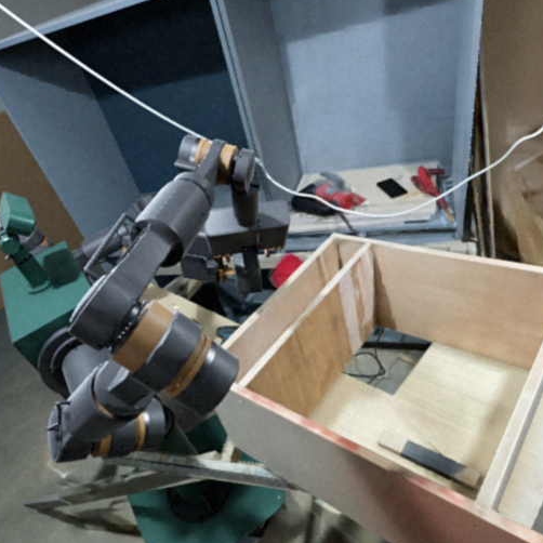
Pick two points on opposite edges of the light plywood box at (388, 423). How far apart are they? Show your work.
Physical span ≈ 60.8 cm
Opposite edges: (361, 525), (437, 249)
Span in the image = √((437 − 361)² + (525 − 249)²) = 286 px
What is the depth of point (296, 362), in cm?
92.2
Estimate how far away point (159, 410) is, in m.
0.70
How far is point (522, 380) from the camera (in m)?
0.97
